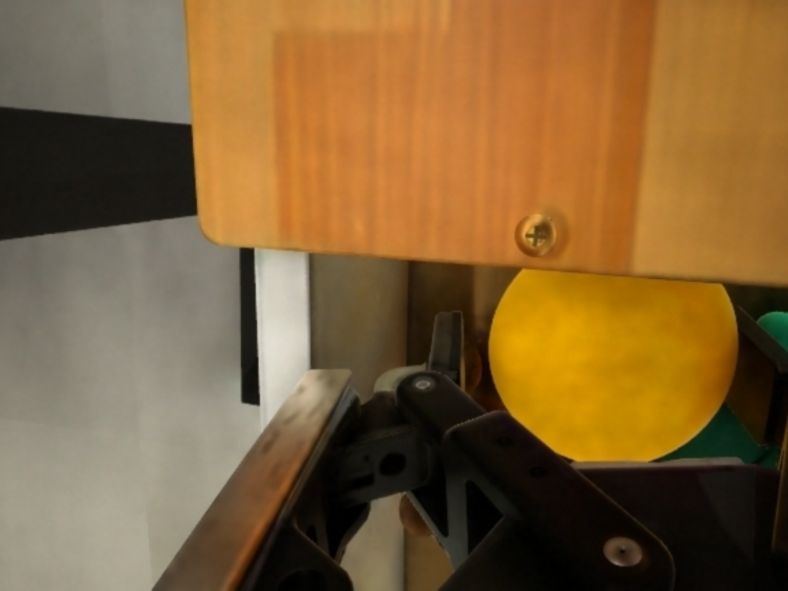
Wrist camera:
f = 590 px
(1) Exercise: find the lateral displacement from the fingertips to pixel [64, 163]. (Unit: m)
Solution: left 0.313 m
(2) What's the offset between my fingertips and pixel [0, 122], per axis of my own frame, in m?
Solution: left 0.320 m, up 0.036 m, forward 0.222 m
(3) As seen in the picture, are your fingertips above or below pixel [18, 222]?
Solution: below
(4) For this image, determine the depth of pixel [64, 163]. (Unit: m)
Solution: about 0.406 m
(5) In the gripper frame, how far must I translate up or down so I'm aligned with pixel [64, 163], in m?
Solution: up 0.004 m
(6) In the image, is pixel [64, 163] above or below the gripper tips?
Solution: above
